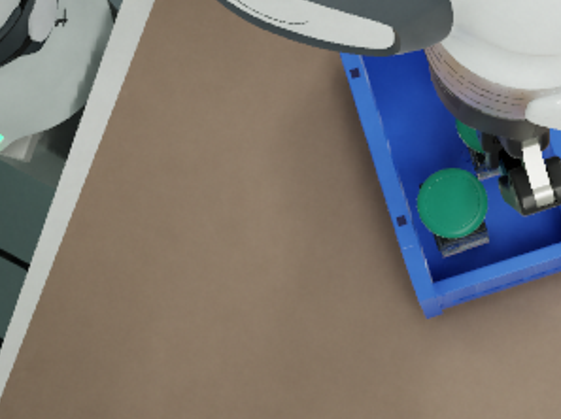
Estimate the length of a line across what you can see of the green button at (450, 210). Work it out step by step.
True size ≈ 3.9 cm
Edge pixels: (421, 221), (487, 197)
Apparent size = √((487 - 421)² + (221 - 197)²) = 70 px
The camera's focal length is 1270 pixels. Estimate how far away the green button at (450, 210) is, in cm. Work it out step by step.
Distance from the camera = focal length · true size / apparent size = 1270 · 3.9 / 70 = 70.8 cm
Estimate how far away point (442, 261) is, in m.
0.79
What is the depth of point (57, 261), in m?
0.80
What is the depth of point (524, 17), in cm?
42.2
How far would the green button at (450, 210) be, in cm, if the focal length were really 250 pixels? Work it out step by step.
Distance from the camera = focal length · true size / apparent size = 250 · 3.9 / 70 = 13.9 cm
